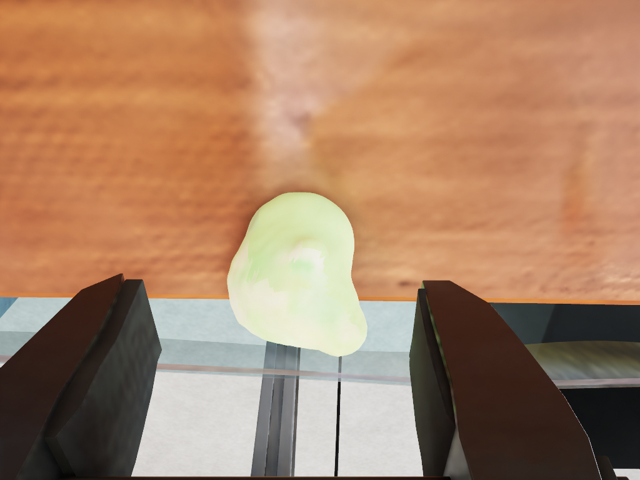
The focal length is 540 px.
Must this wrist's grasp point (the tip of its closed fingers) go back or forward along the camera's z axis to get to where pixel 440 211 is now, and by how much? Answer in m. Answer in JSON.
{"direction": "forward", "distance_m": 0.023}

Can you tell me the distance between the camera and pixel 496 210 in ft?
0.430

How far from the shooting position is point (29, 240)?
0.138m

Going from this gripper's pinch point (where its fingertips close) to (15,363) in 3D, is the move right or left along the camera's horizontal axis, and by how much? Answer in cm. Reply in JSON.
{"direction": "left", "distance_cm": 3.8}

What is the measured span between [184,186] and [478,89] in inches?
2.76

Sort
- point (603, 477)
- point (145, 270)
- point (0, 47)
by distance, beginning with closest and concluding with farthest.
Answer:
point (603, 477), point (0, 47), point (145, 270)

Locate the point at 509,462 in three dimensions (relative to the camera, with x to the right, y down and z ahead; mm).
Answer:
(24, 28, 67)

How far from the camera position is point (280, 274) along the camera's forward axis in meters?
0.110

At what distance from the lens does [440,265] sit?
0.141m

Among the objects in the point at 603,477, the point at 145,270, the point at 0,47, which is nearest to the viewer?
the point at 603,477

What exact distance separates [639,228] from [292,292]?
3.55 inches

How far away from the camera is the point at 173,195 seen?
0.129m

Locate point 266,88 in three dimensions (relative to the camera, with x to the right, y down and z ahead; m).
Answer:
(-0.011, -0.032, 0.114)

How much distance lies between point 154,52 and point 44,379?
2.64 inches

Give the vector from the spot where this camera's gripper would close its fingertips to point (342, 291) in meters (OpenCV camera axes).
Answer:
(0.013, -0.004, 0.007)

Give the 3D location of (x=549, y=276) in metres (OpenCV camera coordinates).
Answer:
(0.061, 0.010, 0.143)

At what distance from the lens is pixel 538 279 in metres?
0.144

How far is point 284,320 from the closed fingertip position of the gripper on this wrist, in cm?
0.3

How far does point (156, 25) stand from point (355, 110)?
1.72 inches

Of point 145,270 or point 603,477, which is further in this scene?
point 145,270

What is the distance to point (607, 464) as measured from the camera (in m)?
0.074

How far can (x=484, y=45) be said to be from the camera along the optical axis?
108 mm

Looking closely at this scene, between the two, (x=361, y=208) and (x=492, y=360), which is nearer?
(x=492, y=360)

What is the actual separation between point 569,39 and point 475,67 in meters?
0.019

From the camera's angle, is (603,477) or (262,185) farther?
(262,185)

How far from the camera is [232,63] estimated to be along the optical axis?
0.111m

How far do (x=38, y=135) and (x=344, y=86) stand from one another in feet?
0.227
